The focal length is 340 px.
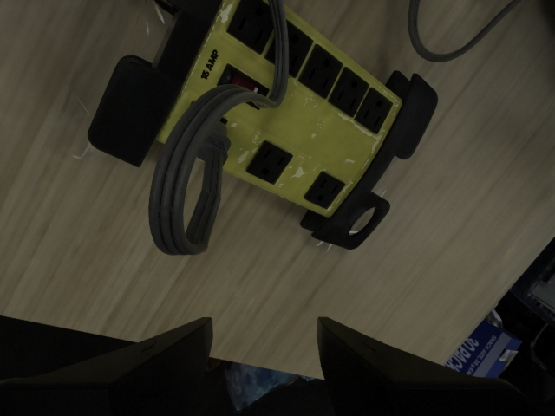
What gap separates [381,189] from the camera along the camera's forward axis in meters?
0.36

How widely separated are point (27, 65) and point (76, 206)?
99mm

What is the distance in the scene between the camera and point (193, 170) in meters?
0.28

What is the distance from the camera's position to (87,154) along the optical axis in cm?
24.8

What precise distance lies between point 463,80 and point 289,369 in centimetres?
38.2

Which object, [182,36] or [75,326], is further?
[75,326]

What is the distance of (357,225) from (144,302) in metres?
0.23

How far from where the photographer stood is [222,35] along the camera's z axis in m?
0.21

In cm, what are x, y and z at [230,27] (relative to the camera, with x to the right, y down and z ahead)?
(-2.8, -10.9, 20.7)

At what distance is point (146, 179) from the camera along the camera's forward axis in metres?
0.27

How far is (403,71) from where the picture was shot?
1.019ft

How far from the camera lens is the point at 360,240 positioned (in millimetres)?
334

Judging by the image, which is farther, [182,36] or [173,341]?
[182,36]

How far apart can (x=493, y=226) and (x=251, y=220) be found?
0.34m

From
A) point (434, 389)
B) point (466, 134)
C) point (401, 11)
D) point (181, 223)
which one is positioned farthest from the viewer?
point (466, 134)

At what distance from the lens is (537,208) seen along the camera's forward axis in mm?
475

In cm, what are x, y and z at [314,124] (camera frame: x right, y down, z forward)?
(2.7, -6.2, 25.5)
